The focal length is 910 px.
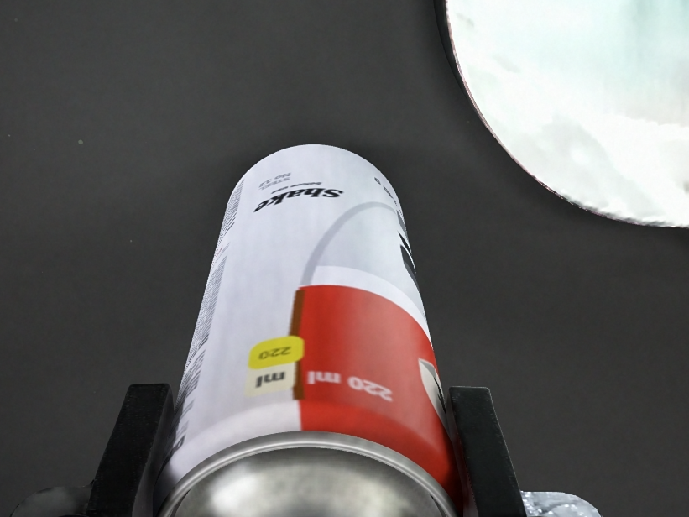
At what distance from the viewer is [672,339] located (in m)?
0.31

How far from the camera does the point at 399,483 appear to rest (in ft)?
0.45

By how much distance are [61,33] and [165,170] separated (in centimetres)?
5.0

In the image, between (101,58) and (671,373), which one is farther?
(671,373)

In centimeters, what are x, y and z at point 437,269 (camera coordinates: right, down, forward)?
(3.0, 0.4, 29.8)

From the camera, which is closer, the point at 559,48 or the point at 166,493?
the point at 166,493

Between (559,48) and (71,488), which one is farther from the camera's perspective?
(559,48)

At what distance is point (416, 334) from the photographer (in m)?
0.18

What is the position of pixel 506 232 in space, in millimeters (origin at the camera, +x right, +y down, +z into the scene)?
(52, -8, 294)

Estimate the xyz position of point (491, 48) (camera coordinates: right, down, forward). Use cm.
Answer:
(4.0, -5.7, 24.8)

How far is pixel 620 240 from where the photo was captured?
29.6 cm

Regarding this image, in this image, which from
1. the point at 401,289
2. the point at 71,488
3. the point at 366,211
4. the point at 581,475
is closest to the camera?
the point at 71,488

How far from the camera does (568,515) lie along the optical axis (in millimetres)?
134

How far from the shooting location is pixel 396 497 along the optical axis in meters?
0.13

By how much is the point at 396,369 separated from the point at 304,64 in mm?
141

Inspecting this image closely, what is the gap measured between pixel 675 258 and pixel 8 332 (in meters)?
0.22

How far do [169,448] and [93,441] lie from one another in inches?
7.47

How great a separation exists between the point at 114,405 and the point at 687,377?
0.654 ft

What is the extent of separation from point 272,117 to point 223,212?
0.114 ft

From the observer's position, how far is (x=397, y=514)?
13.4cm

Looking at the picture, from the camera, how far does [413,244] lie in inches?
11.60

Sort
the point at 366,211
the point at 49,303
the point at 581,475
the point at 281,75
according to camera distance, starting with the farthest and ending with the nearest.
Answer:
1. the point at 581,475
2. the point at 49,303
3. the point at 281,75
4. the point at 366,211

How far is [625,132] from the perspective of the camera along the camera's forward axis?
25.8 centimetres
